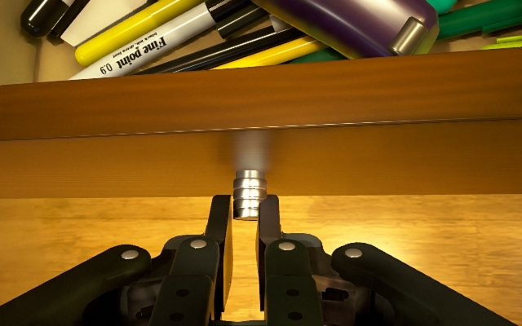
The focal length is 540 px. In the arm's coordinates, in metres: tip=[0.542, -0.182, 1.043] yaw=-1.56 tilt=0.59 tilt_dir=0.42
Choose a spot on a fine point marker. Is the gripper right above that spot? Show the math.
Fine point marker: pixel (116, 62)
Where the gripper would land: (378, 257)
Gap right in the image ~ -0.076 m
Gap up in the image ~ 0.081 m
Image right, in the arm's axes = (cos(yaw), sin(yaw)) = (cos(-1.56), sin(-1.56)) = (0.011, -1.000)
Image up, in the arm's axes = (-sin(yaw), cos(yaw)) = (1.000, 0.011)
Move = gap right * image right + gap up * image up = -0.076 * (0.011, -1.000) + 0.081 * (1.000, 0.011) = (0.080, 0.077) m
Goal = tip + move = (0.542, -0.182) + (0.080, 0.077) = (0.622, -0.105) m
Length of the move = sqrt(0.080**2 + 0.077**2) = 0.111 m
Lined up (within 0.02 m)? 0.111 >= 0.02, so no
